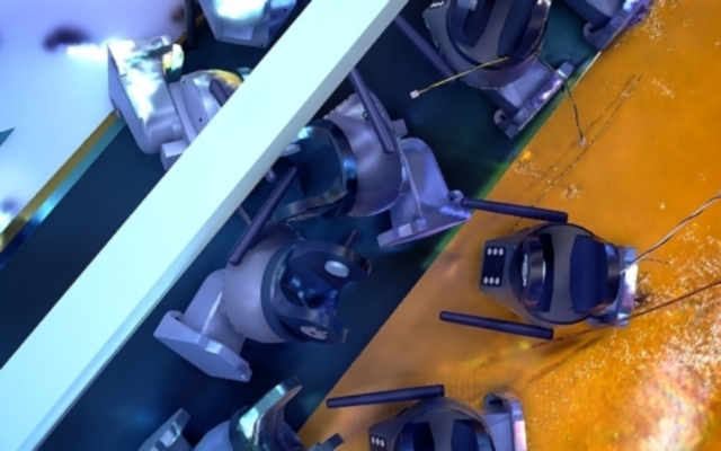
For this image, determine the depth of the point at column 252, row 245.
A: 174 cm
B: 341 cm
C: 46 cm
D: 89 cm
D
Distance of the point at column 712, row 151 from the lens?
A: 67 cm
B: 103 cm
B
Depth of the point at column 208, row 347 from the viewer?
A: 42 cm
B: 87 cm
B
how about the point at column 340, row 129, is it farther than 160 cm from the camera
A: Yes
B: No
B
